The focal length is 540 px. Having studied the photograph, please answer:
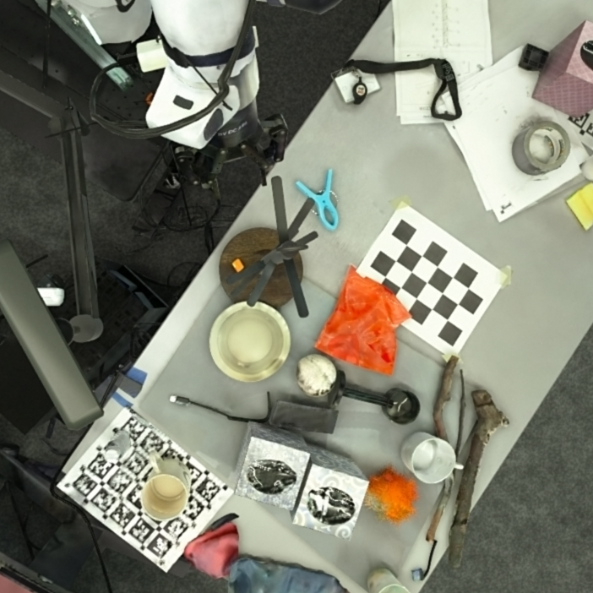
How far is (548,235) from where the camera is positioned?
1171 millimetres

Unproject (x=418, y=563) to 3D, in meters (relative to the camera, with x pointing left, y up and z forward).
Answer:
(-0.255, -0.558, 1.133)

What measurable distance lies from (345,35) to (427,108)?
0.91m

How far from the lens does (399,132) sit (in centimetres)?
113.7

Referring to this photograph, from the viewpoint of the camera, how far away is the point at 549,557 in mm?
1948

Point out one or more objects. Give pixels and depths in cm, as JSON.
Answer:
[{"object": "checkerboard paper sheet", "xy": [421, 264], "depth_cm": 113.7}, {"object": "cream dish", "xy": [241, 327], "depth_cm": 108.9}, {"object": "white paper sheets", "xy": [485, 111], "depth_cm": 115.1}, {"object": "black lanyard strap", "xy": [361, 65], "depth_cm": 110.8}]

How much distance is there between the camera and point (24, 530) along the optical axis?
1.73 m

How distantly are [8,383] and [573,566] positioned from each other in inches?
77.64

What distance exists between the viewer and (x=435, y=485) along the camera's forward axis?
1.13m

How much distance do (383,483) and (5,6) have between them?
1.14 m

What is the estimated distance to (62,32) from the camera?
0.98 metres

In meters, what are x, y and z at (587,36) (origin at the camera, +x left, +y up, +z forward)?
(-0.559, 0.499, 1.045)

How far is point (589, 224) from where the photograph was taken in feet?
3.84

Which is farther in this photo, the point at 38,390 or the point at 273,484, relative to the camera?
the point at 38,390

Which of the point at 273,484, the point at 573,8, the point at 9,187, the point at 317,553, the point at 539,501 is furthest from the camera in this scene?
the point at 539,501

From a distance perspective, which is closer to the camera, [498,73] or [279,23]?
[498,73]

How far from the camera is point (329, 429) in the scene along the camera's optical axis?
1072 millimetres

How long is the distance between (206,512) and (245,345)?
34.4 cm
